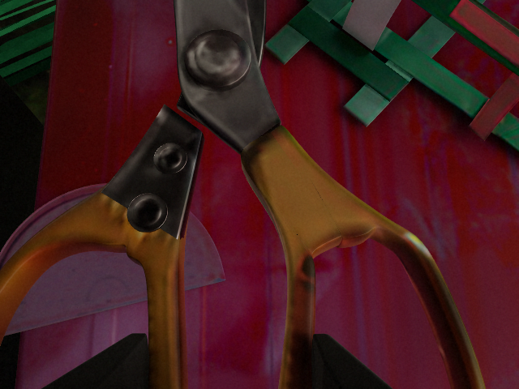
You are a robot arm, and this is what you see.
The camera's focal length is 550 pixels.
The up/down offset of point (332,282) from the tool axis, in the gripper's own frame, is 6.0 centimeters down.
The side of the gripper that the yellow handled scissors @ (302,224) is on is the right.
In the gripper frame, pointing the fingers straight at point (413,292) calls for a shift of 7.4 centimeters to the right and 6.3 centimeters down.
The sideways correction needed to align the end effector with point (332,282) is 3.8 centimeters to the right.
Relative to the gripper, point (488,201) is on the right.
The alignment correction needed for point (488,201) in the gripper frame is 11.2 centimeters to the right and 3.0 centimeters down.
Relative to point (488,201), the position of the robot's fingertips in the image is lower.
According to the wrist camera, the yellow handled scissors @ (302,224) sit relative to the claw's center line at 2.1 centimeters up.
